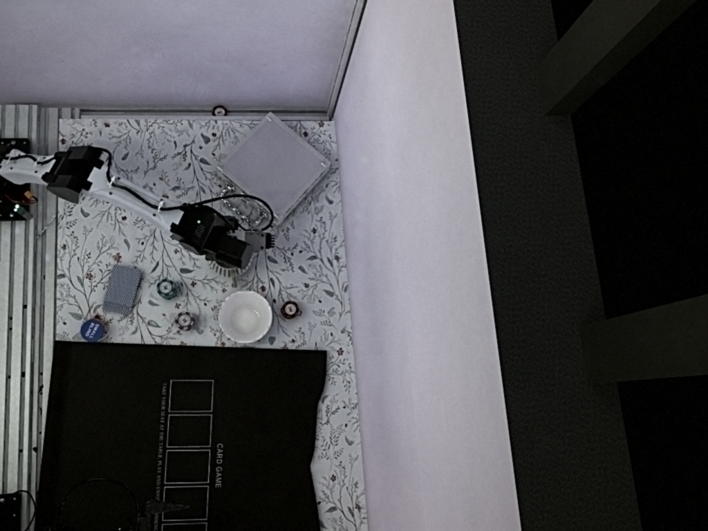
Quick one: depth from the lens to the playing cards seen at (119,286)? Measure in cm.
149
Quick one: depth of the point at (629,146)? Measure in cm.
230
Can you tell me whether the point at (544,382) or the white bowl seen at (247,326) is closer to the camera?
white bowl seen at (247,326)
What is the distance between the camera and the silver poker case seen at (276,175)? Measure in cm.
156
